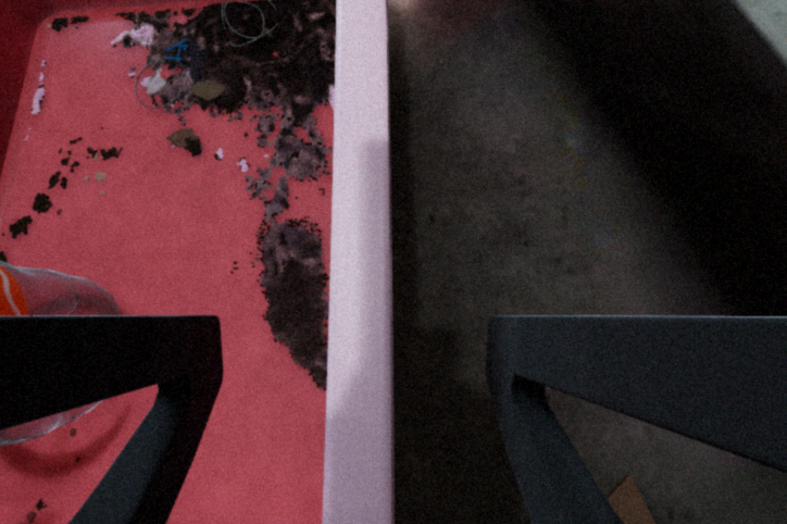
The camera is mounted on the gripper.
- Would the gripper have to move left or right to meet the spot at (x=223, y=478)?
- Left.
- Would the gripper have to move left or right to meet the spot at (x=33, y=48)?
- Left.
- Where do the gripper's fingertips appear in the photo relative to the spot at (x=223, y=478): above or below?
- Above.
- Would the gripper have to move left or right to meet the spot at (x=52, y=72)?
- Left.
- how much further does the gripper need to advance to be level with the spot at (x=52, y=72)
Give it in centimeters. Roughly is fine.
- 30 centimeters.
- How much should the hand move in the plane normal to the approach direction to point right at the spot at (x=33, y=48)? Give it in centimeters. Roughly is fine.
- 29 centimeters left, 14 centimeters up.
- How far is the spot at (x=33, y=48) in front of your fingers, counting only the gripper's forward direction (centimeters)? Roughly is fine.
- 30 centimeters.
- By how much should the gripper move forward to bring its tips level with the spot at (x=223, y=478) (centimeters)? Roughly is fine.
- 15 centimeters.
